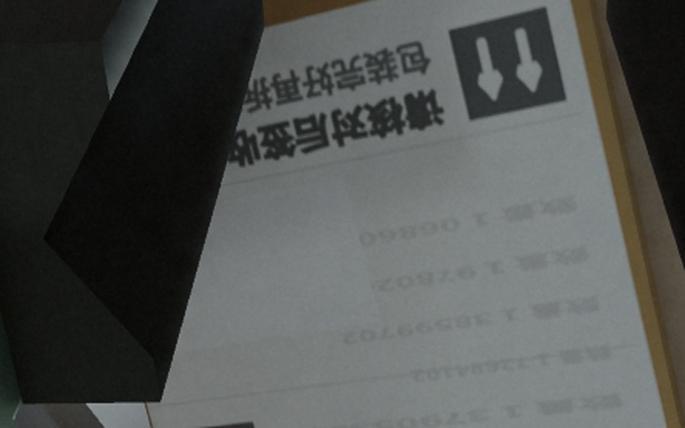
the depth at the spot at (150, 332)?
[A] 27 mm
[B] 43 mm
[C] 67 mm
[D] 17 mm
Answer: [C]
How far away does the spot at (159, 365) sit from the point where this was shot?
[A] 108 mm
[B] 67 mm
[C] 42 mm
[D] 174 mm
Answer: [B]
Please tell me the depth of the spot at (673, 68) as seen from the camera.
[A] 58 mm
[B] 85 mm
Answer: [B]
Check: the spot at (164, 362) nearer than 120 mm to camera?
[A] No
[B] Yes
Answer: [B]
How much farther into the scene does the spot at (665, 289) lie than the spot at (136, 190)?
[A] 83 mm
[B] 58 mm
Answer: [A]
how far between the spot at (665, 289) and the spot at (682, 124)
[A] 149 mm
[B] 80 mm
Answer: [B]
Tell me how far into the scene the spot at (682, 124) sits, measured from the camera.
[A] 115 mm
[B] 80 mm
Answer: [B]
How far is the spot at (673, 68) from the spot at (150, 332)?
[A] 21 mm
[B] 82 mm
[C] 164 mm
[D] 41 mm
Answer: [D]
